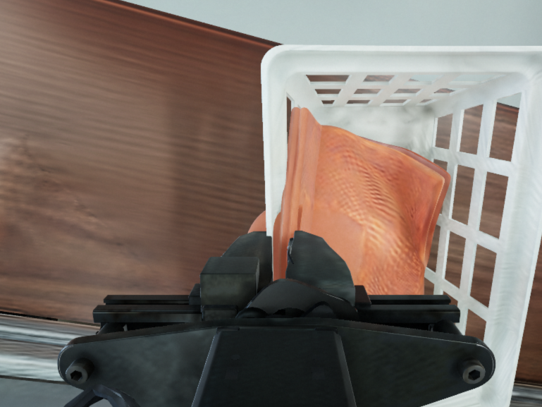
### Judging from the image, how far is the spot at (x=344, y=265) from the white basket near (x=488, y=401), in m?
The distance is about 0.12m.

### How far from the camera would you say the white basket near (x=488, y=401) is, in m?
Approximately 0.17m.

### distance from camera to the spot at (x=157, y=94), in m?
0.21m.

### hey which is further back, the spot at (x=399, y=172) or the spot at (x=344, y=265)
The spot at (x=399, y=172) is farther.

### Could you estimate how far the spot at (x=197, y=280) is from the camera, in m?
0.24m.

### how far away is the spot at (x=257, y=262) from the camera in this shot
Use m.
Looks like 0.11m.

### In this picture, how far from the camera is the spot at (x=522, y=174), in m?
The spot at (x=522, y=174) sits about 0.15m away.

